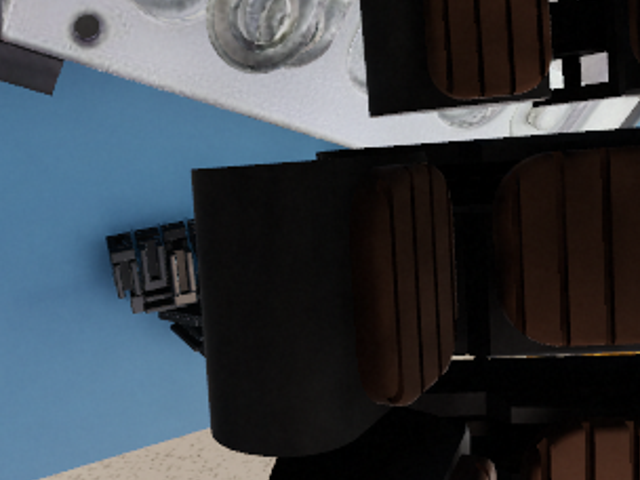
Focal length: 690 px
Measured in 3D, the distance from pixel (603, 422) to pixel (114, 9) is 98 millimetres.
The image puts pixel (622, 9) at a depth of 94 millimetres.
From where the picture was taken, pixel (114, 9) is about 118 millimetres away.
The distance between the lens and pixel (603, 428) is 66 millimetres.
